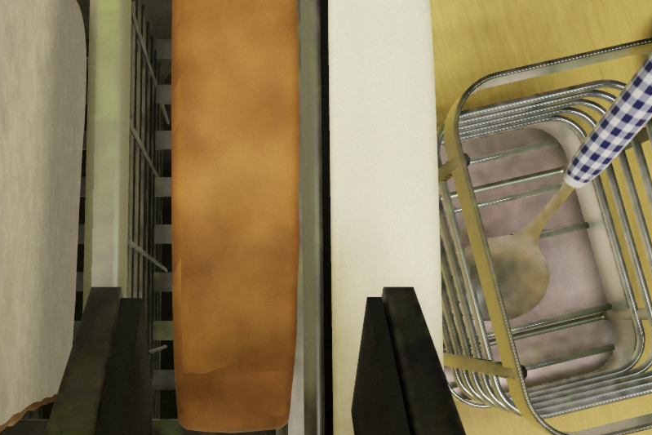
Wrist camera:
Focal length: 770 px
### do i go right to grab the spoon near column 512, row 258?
yes

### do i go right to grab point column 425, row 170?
yes

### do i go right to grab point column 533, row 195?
yes

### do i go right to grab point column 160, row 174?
no

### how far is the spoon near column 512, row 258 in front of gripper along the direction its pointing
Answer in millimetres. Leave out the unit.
134

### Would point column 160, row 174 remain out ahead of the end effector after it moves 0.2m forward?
no

